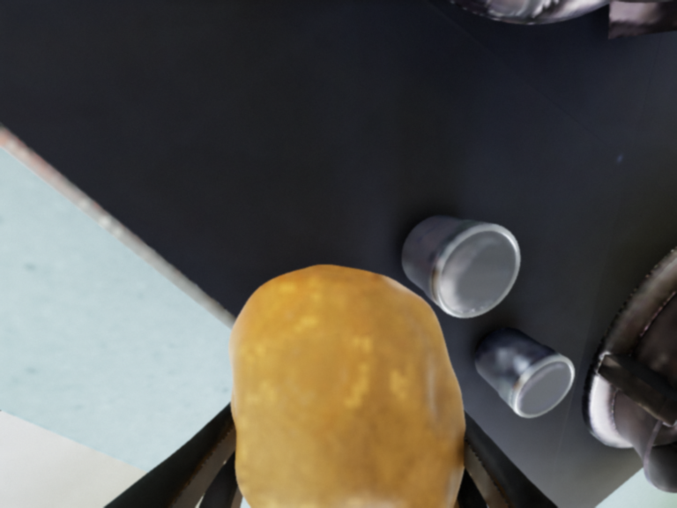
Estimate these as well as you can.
### Distance between the surface at (216, 83) and the surface at (319, 26) please
Use metres. Roughly is fine.
0.04 m

### What is the true 3D distance from the surface at (120, 147) to the stove knob at (514, 365), in metres? Roughly is fine.
0.20 m

### depth of the stove knob at (514, 365)
Use metres. Roughly is fine.
0.14 m

